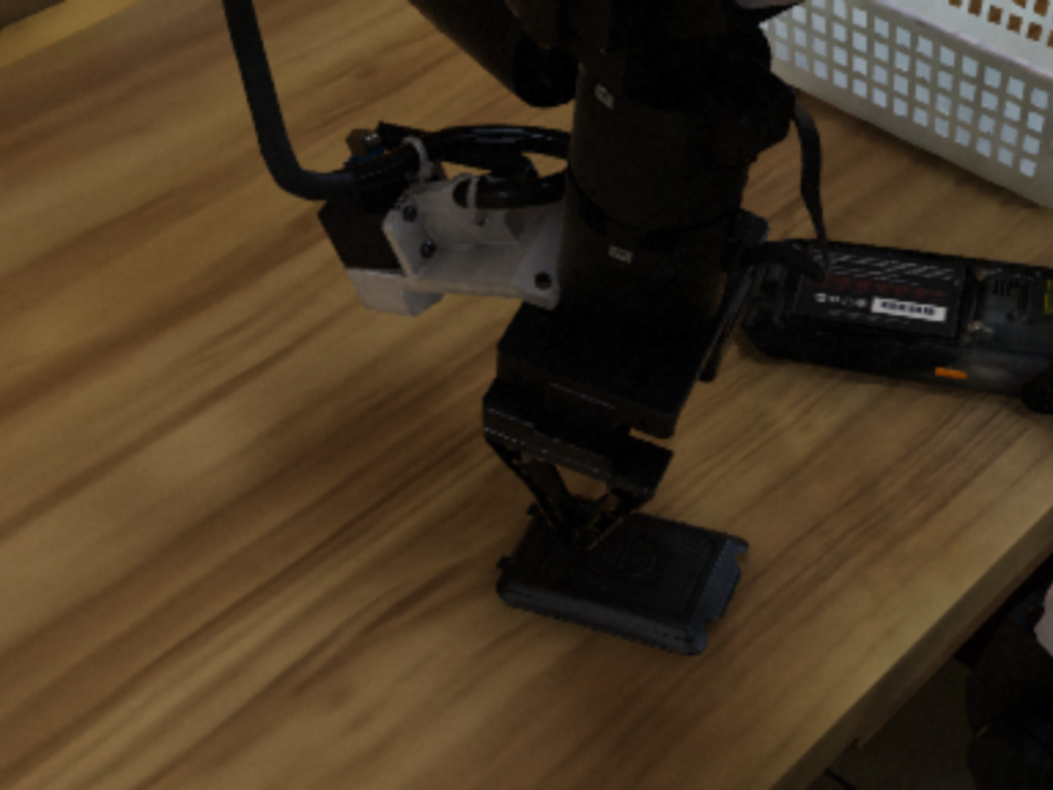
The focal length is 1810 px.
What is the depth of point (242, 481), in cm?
74.6
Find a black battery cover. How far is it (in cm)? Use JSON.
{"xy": [637, 588], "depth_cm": 69.6}
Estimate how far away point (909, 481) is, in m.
0.753
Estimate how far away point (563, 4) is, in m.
0.483
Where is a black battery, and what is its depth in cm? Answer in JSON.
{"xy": [848, 292], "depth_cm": 80.3}
